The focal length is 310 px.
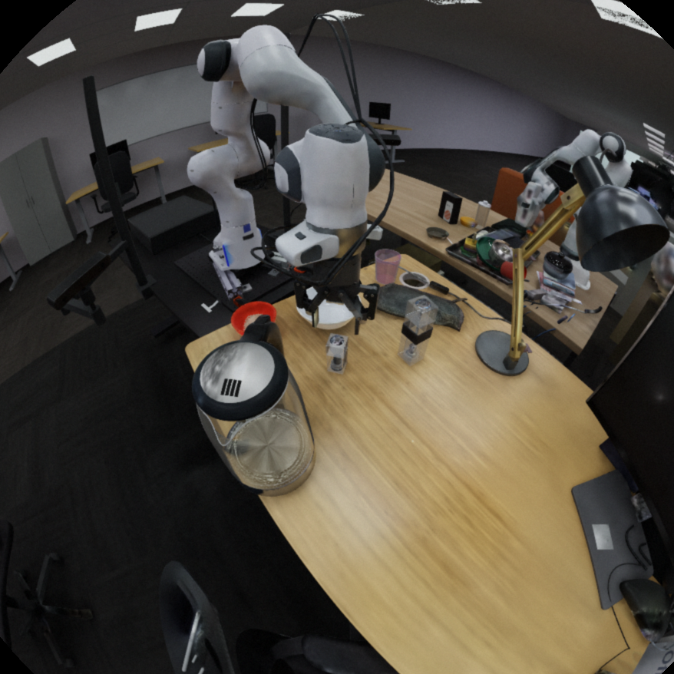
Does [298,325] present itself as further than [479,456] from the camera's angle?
Yes

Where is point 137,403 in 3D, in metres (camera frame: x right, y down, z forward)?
(-1.148, 0.362, 1.488)

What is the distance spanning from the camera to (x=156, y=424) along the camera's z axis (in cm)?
139.7

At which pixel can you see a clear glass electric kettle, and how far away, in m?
(247, 374), 0.335 m

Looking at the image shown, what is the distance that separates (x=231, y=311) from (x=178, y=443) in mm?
880

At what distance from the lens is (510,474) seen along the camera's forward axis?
0.469m

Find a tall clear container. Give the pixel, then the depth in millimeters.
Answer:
[414, 344], 610 millimeters

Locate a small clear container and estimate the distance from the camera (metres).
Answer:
(334, 365), 0.631 metres

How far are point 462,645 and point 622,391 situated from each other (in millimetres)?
478

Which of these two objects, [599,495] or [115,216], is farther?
[115,216]

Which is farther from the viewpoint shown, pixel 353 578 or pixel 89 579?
pixel 89 579

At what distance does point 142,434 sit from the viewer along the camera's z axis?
1.348 m

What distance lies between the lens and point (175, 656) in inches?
11.67

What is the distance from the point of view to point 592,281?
114.0 centimetres

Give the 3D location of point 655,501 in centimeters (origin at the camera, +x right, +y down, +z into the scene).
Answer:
(51.5, 25.6, 24.9)

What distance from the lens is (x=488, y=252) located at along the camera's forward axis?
43.90 inches

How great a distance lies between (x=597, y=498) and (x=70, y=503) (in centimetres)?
209.3

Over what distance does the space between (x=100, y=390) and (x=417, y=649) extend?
2071 millimetres

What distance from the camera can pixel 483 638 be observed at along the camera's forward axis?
26.5 centimetres

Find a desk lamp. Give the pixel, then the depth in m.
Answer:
(606,216), 0.252 m

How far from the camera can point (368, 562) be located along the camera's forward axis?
379 mm
